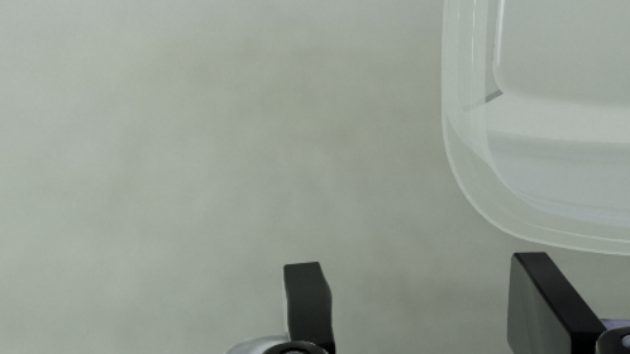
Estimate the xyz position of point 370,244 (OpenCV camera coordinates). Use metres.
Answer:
(0.020, 0.025, 0.294)

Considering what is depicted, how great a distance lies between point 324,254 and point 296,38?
3.03 inches

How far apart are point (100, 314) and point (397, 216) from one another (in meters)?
0.110

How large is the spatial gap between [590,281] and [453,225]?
0.069 meters

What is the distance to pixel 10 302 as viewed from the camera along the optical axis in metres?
0.258

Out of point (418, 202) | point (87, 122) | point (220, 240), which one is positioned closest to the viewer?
point (87, 122)

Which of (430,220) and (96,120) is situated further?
(430,220)

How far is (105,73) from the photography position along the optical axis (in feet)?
0.835

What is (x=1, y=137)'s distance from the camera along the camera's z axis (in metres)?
0.248

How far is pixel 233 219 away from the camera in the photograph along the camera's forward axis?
27.6 cm

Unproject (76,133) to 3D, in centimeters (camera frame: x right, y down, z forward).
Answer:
(-7.5, -1.4, 25.5)

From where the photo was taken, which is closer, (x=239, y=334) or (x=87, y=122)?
(x=87, y=122)

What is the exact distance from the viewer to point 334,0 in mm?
274

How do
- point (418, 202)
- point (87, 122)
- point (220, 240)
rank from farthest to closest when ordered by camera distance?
1. point (418, 202)
2. point (220, 240)
3. point (87, 122)

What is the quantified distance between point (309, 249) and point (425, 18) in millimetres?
92

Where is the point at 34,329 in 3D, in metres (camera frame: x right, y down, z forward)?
(-0.091, 0.049, 0.261)

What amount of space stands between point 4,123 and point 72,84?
24mm

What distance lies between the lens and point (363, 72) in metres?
0.282

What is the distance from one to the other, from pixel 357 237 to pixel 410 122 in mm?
46

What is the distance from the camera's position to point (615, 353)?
0.122 meters

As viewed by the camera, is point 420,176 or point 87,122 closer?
point 87,122

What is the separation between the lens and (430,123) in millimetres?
294

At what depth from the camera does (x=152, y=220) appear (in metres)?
0.267
